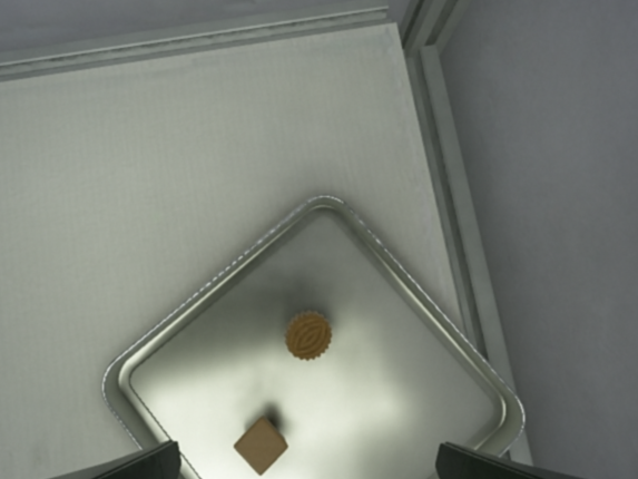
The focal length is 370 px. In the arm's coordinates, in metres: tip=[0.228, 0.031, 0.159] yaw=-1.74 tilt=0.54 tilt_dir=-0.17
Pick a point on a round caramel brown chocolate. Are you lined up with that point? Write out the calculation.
Round caramel brown chocolate: pixel (315, 331)
Where the gripper would land: (300, 375)
Gap right in the picture ≈ 0.007 m
Gap up in the picture ≈ 0.028 m
Picture right, in the arm's axes = (cos(yaw), sin(yaw)) = (cos(-1.74), sin(-1.74)) = (-0.168, -0.986)
Picture up, in the arm's axes = (-sin(yaw), cos(yaw)) = (0.986, -0.168)
Move = gap right * picture right + gap up * picture up = 0.007 * (-0.168, -0.986) + 0.028 * (0.986, -0.168) = (0.026, -0.012) m
New position = tip + move = (0.228, 0.031) + (0.026, -0.012) = (0.254, 0.019) m
Distance to move = sqrt(0.026^2 + (-0.012)^2) = 0.029 m
Lined up (within 0.02 m)? 0.029 >= 0.02, so no
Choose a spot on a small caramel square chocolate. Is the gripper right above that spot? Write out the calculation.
Small caramel square chocolate: pixel (259, 445)
Where the gripper would land: (300, 375)
Gap right in the picture ≈ -0.023 m
Gap up in the picture ≈ -0.033 m
Picture right, in the arm's axes = (cos(yaw), sin(yaw)) = (cos(-1.74), sin(-1.74)) = (-0.168, -0.986)
Picture up, in the arm's axes = (-sin(yaw), cos(yaw)) = (0.986, -0.168)
Move = gap right * picture right + gap up * picture up = -0.023 * (-0.168, -0.986) + (-0.033) * (0.986, -0.168) = (-0.029, 0.028) m
New position = tip + move = (0.228, 0.031) + (-0.029, 0.028) = (0.199, 0.059) m
Distance to move = sqrt((-0.029)^2 + 0.028^2) = 0.040 m
Lined up (within 0.02 m)? 0.040 >= 0.02, so no
